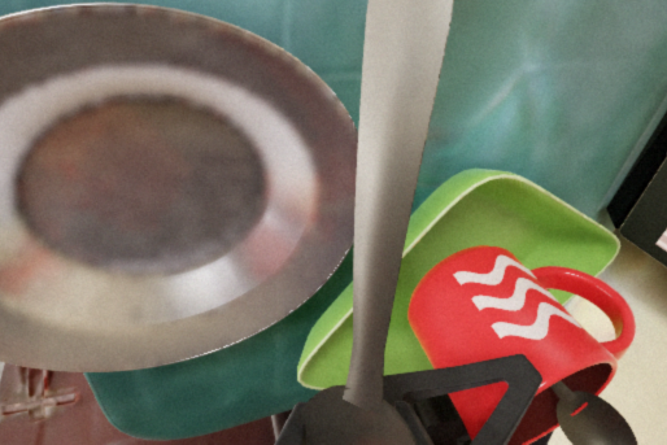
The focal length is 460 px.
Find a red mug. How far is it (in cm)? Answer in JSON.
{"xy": [489, 296], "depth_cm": 24.7}
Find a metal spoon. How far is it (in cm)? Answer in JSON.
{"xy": [392, 126], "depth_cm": 8.1}
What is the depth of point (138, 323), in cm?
25.5
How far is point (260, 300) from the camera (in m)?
0.272
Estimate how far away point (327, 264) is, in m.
0.265
